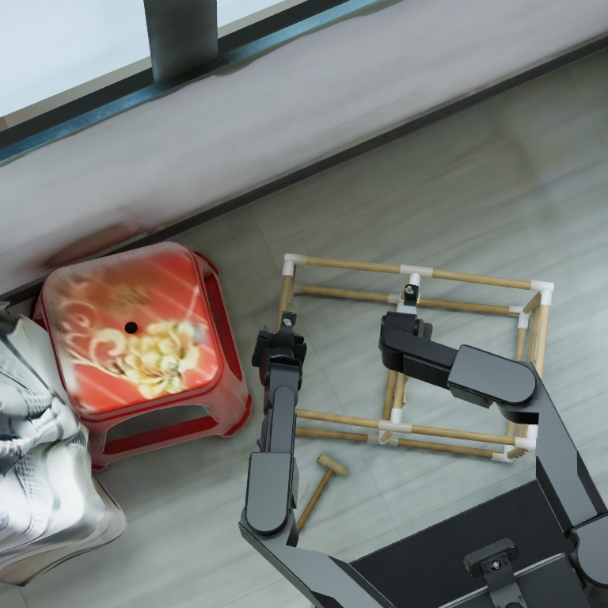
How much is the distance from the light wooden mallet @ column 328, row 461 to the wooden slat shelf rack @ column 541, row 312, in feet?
2.0
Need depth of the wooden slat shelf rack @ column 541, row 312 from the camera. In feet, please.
12.8
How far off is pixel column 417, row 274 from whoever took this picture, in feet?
12.7
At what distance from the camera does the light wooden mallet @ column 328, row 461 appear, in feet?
13.6
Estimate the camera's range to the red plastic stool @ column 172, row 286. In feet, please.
12.2
